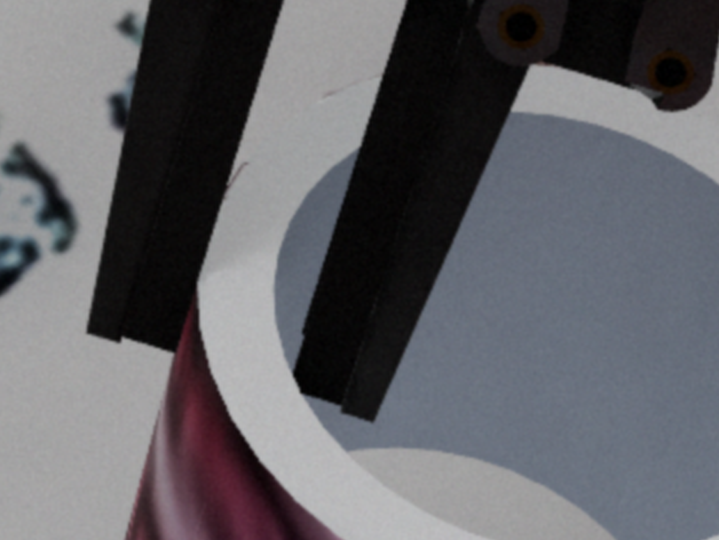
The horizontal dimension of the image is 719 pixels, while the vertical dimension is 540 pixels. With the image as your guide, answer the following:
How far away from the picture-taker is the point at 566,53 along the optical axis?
0.583 m

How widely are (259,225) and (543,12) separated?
56 millimetres

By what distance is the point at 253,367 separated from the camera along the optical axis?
1.948 ft

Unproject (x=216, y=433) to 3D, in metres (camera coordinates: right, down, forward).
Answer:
(-0.019, 0.021, 0.595)

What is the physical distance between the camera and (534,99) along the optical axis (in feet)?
2.080

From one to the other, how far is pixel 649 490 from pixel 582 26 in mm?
114

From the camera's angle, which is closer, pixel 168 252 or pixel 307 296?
pixel 168 252

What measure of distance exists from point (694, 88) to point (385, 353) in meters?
0.057

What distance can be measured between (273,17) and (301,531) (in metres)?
0.066

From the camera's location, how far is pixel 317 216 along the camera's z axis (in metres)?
0.626

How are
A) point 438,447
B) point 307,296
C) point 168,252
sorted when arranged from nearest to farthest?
1. point 168,252
2. point 307,296
3. point 438,447

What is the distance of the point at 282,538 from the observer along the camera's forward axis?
0.589 metres

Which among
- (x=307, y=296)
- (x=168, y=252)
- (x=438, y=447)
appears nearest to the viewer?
(x=168, y=252)

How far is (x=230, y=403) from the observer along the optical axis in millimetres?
590

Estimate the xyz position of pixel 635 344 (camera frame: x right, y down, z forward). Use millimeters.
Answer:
(40, 11, 660)

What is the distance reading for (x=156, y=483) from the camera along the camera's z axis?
2.048 feet

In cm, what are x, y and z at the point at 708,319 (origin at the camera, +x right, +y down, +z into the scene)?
(4.9, 0.7, 64.6)

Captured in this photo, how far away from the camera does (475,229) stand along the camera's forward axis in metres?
0.651

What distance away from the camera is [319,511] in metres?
0.581

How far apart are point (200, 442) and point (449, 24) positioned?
64 millimetres

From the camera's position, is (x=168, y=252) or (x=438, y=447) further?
(x=438, y=447)

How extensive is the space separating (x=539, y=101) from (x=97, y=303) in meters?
0.073
